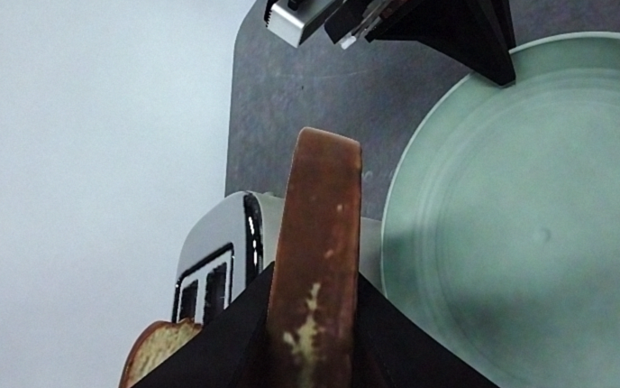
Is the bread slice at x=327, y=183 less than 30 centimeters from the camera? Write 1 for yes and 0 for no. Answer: 1
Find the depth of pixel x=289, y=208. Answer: 10.2 centimeters
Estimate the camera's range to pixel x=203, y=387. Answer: 7.1 centimeters
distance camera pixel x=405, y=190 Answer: 29.6 centimeters
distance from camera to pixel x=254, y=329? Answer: 8.7 centimeters
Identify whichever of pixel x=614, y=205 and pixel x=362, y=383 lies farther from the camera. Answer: pixel x=614, y=205
